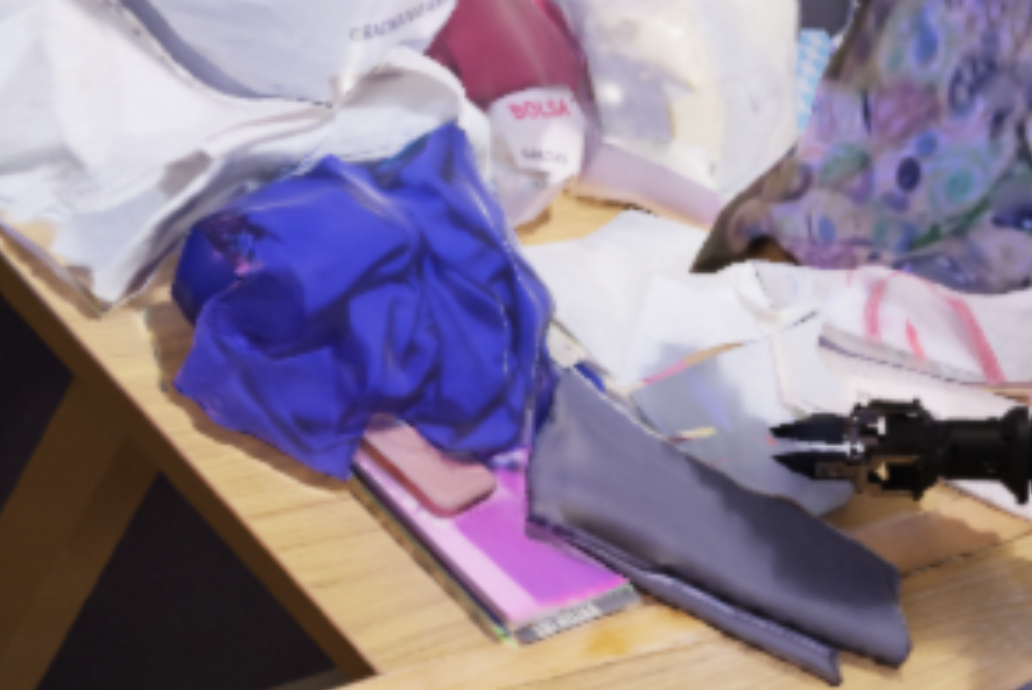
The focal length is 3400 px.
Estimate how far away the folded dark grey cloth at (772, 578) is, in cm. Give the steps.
Real span ≈ 31.6 cm
Endpoints: (535, 436), (905, 658)
Span in the image = √((905 − 535)² + (658 − 436)²) = 431 px
Distance from the camera = focal length × real span ÷ span in the image = 3400 × 31.6 ÷ 431 = 249.3 cm
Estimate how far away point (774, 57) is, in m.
3.004
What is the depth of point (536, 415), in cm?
246.5
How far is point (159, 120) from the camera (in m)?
2.355
